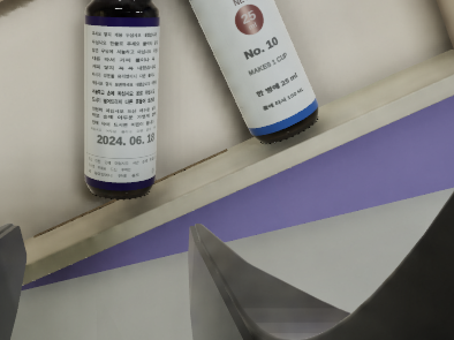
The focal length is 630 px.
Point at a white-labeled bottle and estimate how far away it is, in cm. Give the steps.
Position in the image: (120, 150)
Edges: (84, 99), (157, 99)
Size in pixels = 157 - 84 = 73 px
Actual size ≈ 2.4 cm
Depth = focal length × actual size / size in pixels = 630 × 2.4 / 73 = 20.7 cm
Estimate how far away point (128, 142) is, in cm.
20.0
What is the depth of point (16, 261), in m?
0.128
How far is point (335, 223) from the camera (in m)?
0.234
